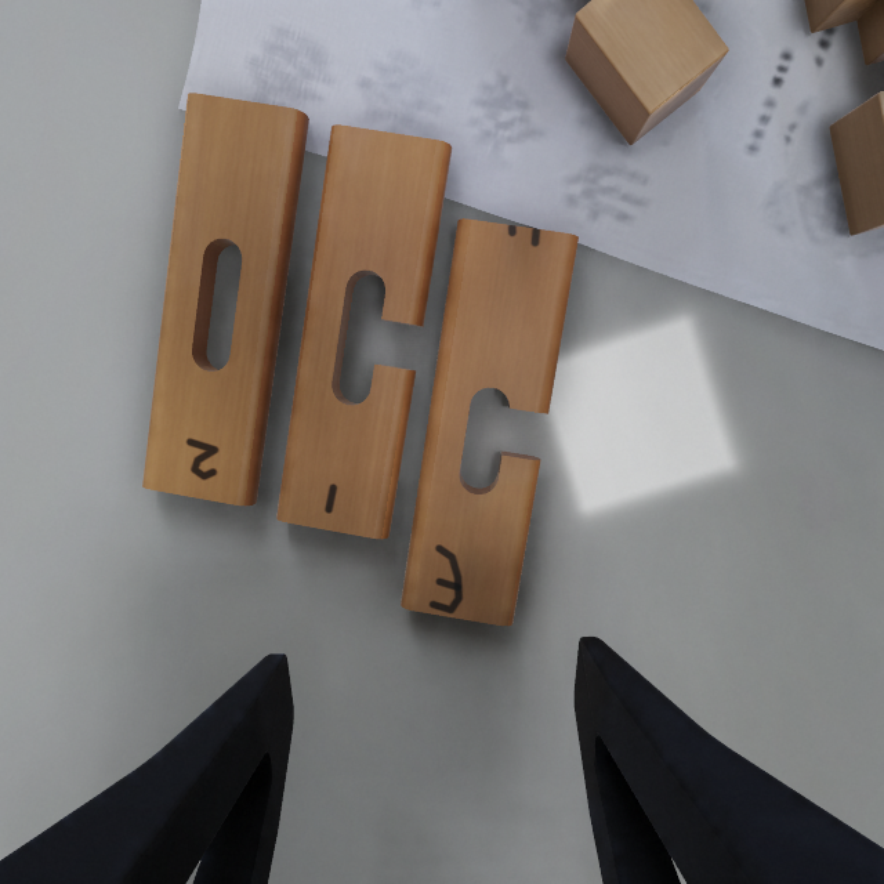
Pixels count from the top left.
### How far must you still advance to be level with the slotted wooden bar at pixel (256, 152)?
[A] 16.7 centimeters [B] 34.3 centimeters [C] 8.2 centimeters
C

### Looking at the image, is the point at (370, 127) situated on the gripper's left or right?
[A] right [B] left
B

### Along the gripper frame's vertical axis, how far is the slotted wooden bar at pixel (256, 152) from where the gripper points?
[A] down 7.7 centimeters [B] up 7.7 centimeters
B

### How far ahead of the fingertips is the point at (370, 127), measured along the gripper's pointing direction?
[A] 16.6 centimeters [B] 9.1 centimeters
B

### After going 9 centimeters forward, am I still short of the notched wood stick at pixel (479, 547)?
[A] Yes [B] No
B

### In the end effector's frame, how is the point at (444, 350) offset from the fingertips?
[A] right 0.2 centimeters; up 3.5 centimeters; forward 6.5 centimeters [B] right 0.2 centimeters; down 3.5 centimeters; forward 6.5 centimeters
A

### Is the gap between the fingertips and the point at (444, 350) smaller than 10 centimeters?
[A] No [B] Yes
B

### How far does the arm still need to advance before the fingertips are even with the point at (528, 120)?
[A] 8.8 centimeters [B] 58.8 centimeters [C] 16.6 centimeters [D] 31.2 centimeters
A

